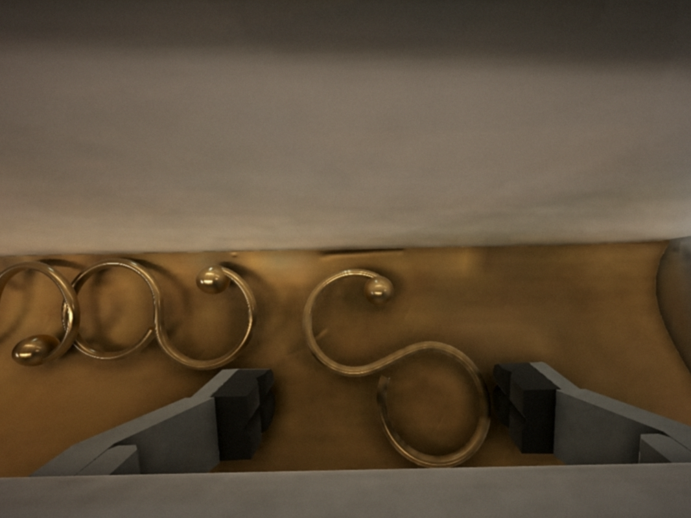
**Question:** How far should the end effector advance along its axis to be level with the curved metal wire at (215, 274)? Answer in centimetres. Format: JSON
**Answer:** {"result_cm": 0.6}

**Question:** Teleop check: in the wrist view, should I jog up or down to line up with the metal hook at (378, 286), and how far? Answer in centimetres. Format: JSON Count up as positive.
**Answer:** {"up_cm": 3.2}

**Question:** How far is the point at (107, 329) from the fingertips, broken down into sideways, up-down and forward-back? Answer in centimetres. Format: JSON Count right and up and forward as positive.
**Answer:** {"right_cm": -10.4, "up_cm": 1.4, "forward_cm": 1.4}

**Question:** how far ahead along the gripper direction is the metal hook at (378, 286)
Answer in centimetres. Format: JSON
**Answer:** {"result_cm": 0.5}

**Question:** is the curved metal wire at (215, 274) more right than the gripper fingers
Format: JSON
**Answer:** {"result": false}

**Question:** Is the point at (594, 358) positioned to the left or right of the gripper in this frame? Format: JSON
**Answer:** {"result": "right"}

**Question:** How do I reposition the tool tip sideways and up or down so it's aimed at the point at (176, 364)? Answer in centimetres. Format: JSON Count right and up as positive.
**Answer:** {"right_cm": -7.4, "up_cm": 0.3}

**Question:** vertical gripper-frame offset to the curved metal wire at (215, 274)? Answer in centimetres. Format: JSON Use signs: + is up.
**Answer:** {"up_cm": 3.6}

